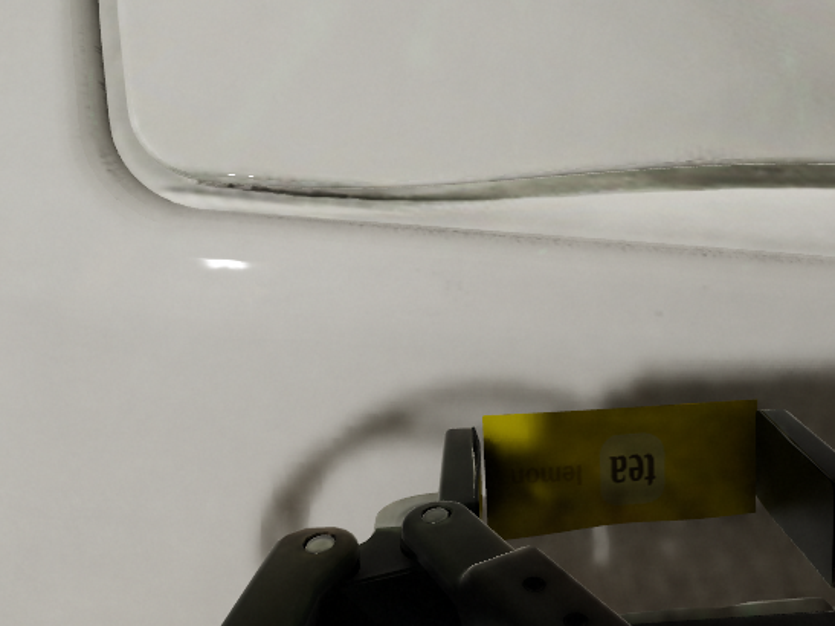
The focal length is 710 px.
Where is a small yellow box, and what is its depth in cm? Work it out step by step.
Position in the image: (582, 486)
Endpoints: (485, 478), (755, 462)
Size in pixels = √((755 - 485)² + (478 - 462)²) = 270 px
Actual size ≈ 6.2 cm
Depth = focal length · actual size / size in pixels = 710 · 6.2 / 270 = 16.3 cm
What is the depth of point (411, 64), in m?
0.216
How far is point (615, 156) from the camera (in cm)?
21.0
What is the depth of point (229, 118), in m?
0.208
